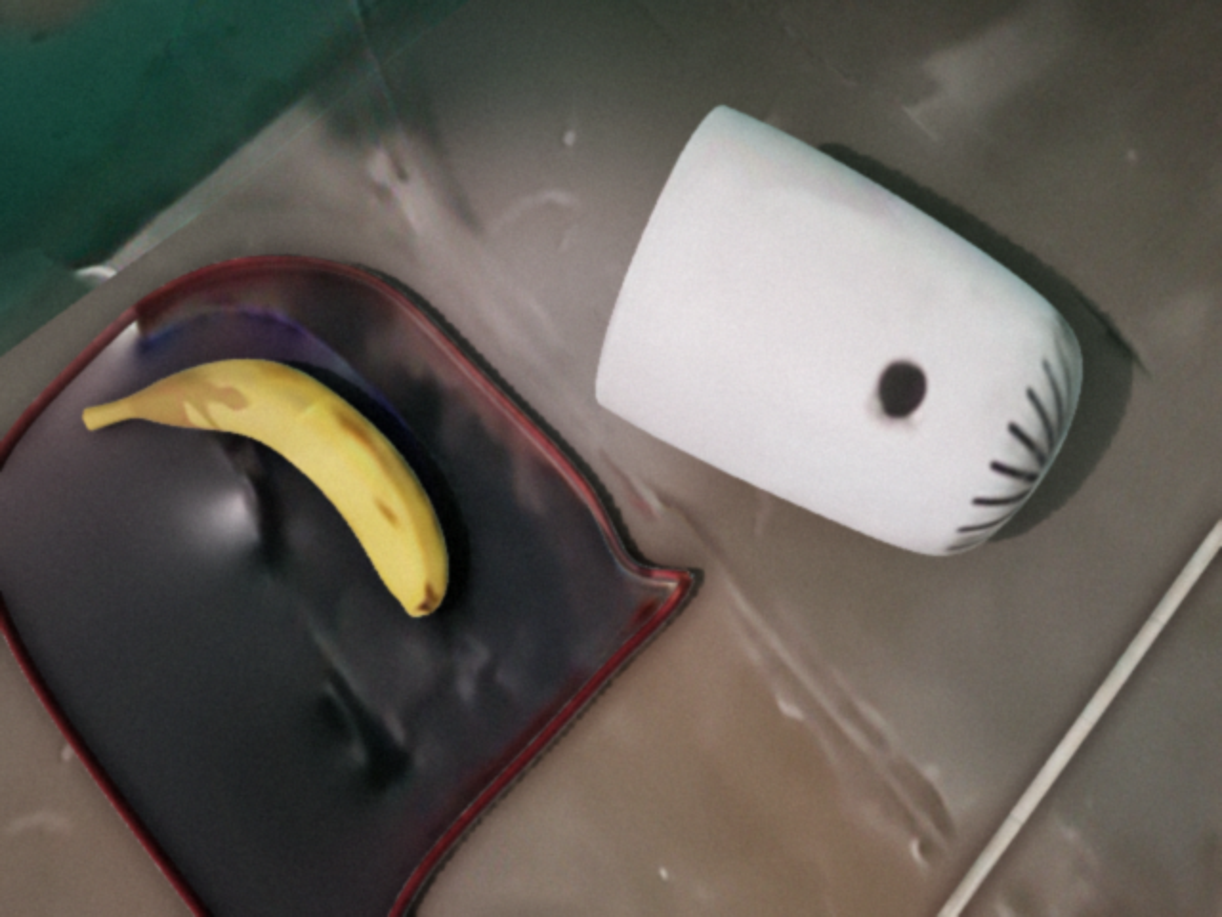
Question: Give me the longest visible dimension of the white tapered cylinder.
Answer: about 14.3 centimeters

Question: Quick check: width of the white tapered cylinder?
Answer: about 10.0 centimeters

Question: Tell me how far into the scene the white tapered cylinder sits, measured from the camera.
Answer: about 38.3 centimeters

